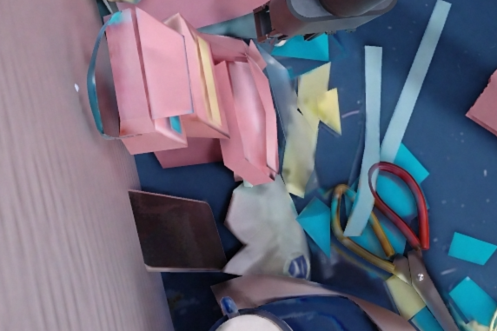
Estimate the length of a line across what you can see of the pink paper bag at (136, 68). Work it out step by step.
Physical span: about 12.2 cm
Opposite edges: (128, 7), (147, 152)
Span in pixels = sqrt((147 - 128)^2 + (152 - 7)^2) = 146 px
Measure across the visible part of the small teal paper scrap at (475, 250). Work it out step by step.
Physical span: about 4.0 cm
Opposite edges: (451, 243), (490, 255)
Span in pixels = sqrt((490 - 451)^2 + (255 - 243)^2) = 41 px
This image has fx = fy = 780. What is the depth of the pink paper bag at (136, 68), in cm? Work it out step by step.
Distance from the camera = focal length * physical span / span in pixels = 780 * 12.2 / 146 = 65.2 cm
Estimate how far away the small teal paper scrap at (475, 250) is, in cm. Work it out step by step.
Distance from the camera = focal length * physical span / span in pixels = 780 * 4.0 / 41 = 76.1 cm
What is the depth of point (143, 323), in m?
0.56
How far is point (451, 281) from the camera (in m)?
0.77
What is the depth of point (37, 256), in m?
0.36
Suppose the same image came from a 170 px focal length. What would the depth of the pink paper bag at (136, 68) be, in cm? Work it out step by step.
Distance from the camera = focal length * physical span / span in pixels = 170 * 12.2 / 146 = 14.2 cm
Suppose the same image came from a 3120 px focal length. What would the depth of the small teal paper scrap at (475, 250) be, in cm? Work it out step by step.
Distance from the camera = focal length * physical span / span in pixels = 3120 * 4.0 / 41 = 304.4 cm
